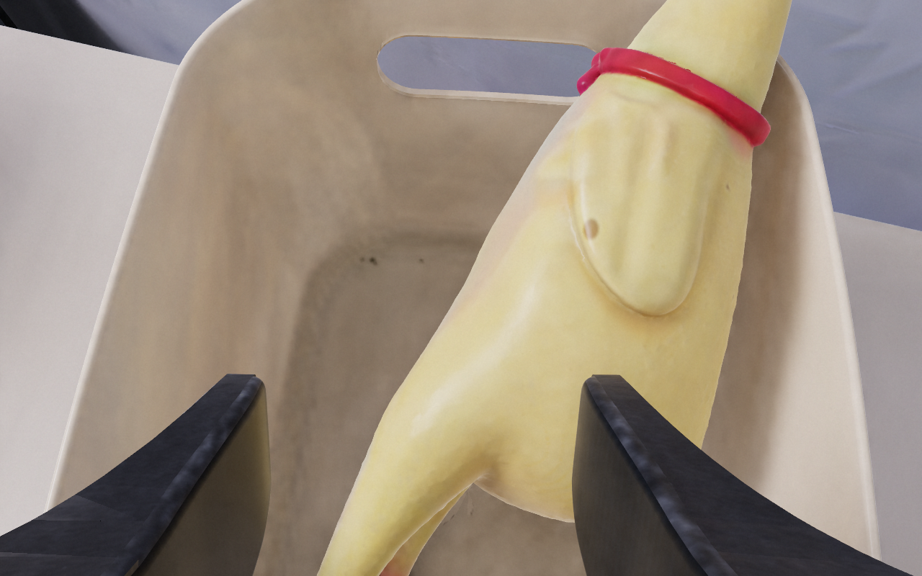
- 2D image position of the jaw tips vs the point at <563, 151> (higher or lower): lower
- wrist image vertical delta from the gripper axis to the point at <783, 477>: 6.4 centimeters down
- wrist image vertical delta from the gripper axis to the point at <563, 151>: 1.7 centimeters up
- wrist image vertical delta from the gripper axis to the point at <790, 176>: 0.5 centimeters up
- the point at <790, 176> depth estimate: 23.0 centimeters
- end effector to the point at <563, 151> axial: 9.7 centimeters
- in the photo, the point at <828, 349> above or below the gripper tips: above
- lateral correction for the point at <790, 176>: 10.0 centimeters to the right
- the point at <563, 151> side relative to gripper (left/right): right
